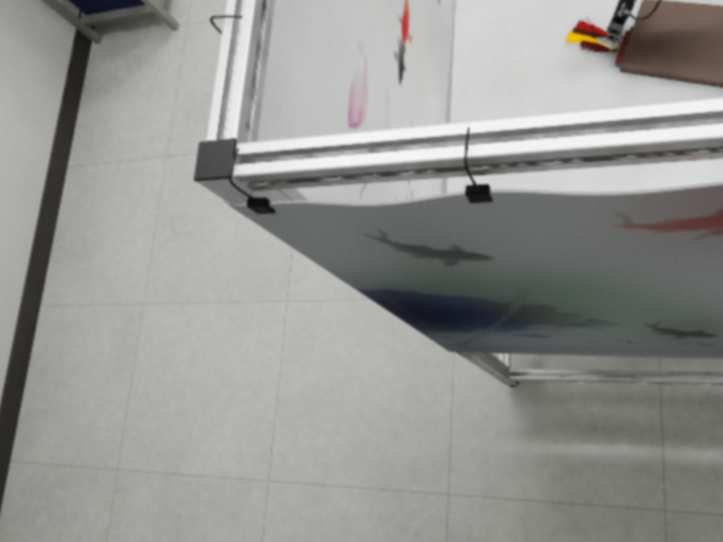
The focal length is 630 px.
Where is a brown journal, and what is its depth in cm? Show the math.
Location: (691, 40)
Edge pixels: (684, 82), (696, 2)
Size in the image = √((696 − 684)² + (82 − 2)²) = 81 px
True size ≈ 15.5 cm
Depth = focal length × true size ÷ size in the image = 630 × 15.5 ÷ 81 = 120.6 cm
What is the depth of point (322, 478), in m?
1.978
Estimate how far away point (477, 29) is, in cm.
132.4
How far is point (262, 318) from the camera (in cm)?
217.8
